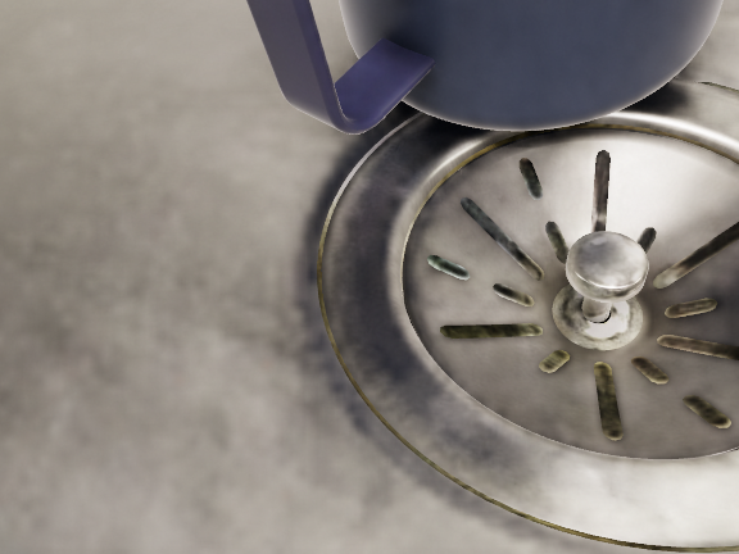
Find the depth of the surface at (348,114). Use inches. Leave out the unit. 5.0
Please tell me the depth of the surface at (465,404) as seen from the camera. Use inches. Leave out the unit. 4.4
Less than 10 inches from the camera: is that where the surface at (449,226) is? yes
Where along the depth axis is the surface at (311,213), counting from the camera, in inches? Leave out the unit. 5.6
